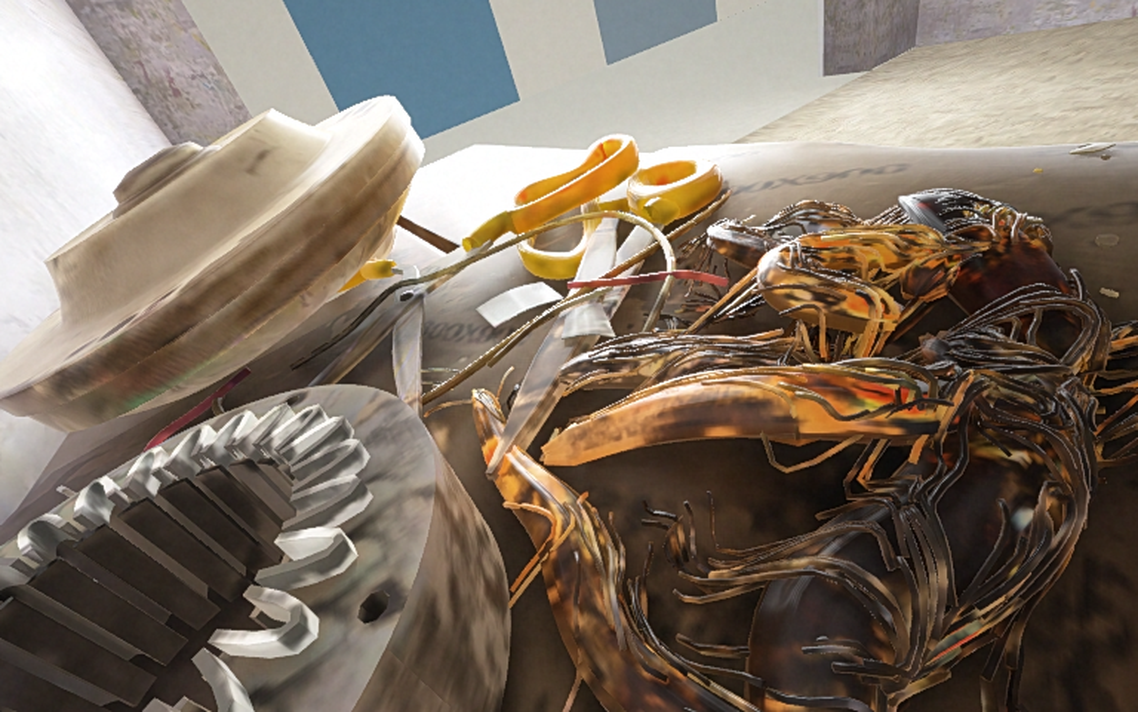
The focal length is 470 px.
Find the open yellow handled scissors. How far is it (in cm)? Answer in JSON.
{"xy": [584, 186], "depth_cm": 20.4}
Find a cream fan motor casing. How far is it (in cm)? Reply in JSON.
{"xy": [181, 235], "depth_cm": 16.5}
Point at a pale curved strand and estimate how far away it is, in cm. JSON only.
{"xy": [603, 214], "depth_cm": 18.4}
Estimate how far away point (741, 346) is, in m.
0.096
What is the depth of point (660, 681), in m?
0.059
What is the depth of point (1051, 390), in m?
0.070
